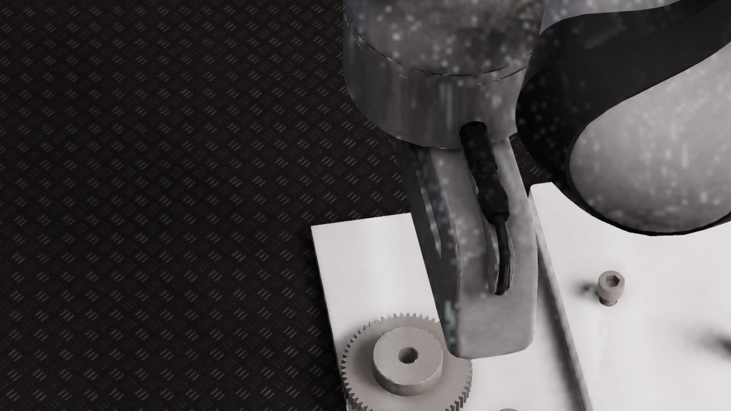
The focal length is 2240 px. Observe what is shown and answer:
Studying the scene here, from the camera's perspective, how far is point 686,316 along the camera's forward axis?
1.084 m

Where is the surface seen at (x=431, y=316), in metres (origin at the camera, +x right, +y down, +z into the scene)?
(0.032, 0.055, 1.098)

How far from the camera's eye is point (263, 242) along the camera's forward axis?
1133mm

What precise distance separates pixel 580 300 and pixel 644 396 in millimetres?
61

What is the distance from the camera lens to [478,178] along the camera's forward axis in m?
0.883

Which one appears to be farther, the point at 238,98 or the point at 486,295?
the point at 238,98

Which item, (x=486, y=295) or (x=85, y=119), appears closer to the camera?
(x=486, y=295)

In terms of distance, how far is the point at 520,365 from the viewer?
1.082 m

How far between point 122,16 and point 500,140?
37.2 centimetres

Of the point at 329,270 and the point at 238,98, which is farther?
the point at 238,98

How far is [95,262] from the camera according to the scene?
1.122 meters

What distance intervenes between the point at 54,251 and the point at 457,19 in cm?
34.5

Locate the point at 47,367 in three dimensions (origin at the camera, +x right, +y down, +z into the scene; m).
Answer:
(-0.154, 0.079, 1.082)

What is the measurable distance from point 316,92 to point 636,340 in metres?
0.233

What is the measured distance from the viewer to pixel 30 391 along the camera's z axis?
1074 millimetres

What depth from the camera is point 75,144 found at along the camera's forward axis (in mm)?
1167

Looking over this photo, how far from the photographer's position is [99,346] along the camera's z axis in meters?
1.091
